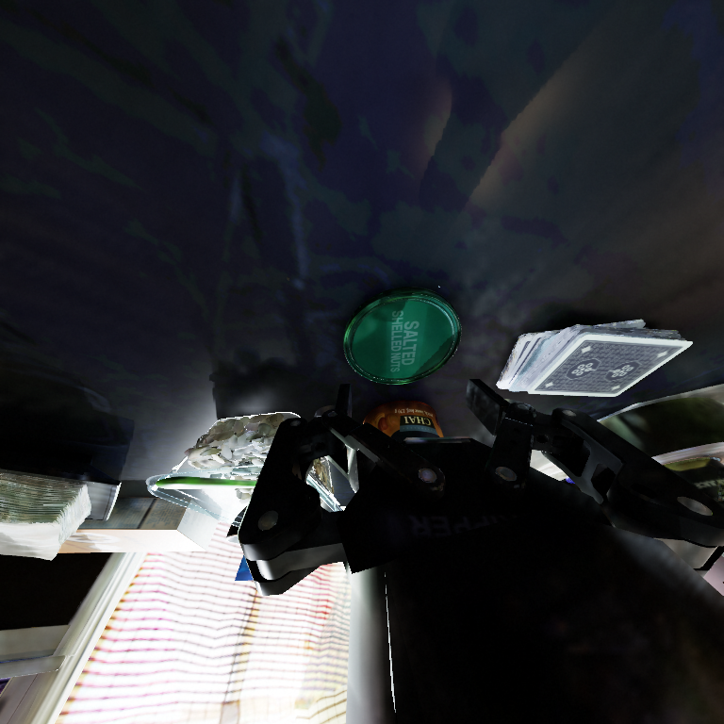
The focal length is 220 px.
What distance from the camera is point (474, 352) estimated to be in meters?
0.178

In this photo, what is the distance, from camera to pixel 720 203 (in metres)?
0.112

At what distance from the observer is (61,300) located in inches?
5.35

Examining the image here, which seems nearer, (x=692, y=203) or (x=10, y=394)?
(x=692, y=203)

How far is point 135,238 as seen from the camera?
11.4cm

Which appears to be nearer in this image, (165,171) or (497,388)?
(165,171)

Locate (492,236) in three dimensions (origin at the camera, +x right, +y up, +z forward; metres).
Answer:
(0.072, 0.070, 0.119)

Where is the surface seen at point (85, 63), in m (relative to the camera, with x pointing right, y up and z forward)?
(-0.098, 0.106, 0.077)

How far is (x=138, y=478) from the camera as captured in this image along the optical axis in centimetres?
33.8

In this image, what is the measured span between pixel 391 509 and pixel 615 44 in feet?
0.592

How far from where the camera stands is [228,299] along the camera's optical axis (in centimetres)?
13.9

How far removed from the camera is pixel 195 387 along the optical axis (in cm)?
19.7

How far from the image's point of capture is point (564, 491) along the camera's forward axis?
0.232 feet

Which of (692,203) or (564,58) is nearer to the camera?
(564,58)

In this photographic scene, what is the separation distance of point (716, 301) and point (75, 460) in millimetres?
636

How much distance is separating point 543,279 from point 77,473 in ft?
1.552

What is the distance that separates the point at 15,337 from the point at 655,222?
0.412 meters

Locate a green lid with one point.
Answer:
(416, 336)
